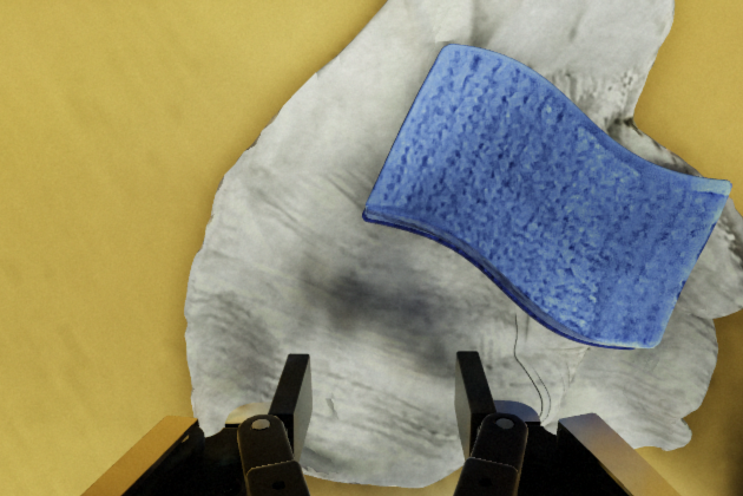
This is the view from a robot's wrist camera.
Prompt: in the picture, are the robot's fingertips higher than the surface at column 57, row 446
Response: yes

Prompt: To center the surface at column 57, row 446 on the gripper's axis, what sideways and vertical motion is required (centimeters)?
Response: 12.9 cm to the left, 4.4 cm down

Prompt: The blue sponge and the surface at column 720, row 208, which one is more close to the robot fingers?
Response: the blue sponge

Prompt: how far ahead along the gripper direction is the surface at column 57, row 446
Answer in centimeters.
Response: 2.1 cm

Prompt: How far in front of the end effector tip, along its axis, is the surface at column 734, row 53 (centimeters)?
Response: 8.6 cm

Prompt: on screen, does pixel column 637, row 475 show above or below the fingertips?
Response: below

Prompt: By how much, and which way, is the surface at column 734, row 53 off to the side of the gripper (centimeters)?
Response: 14.7 cm to the right

